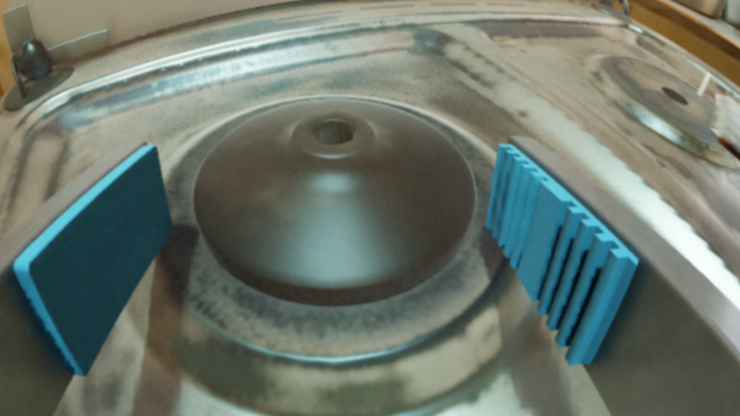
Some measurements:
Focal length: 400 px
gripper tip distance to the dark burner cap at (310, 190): 8 mm.
